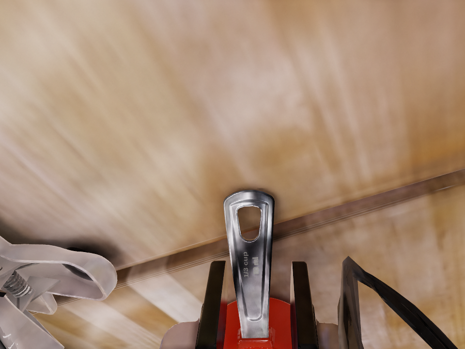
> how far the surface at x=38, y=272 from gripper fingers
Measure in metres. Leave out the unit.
0.113
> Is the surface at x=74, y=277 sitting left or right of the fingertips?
left
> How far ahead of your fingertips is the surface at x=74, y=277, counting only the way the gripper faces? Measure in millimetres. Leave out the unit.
8
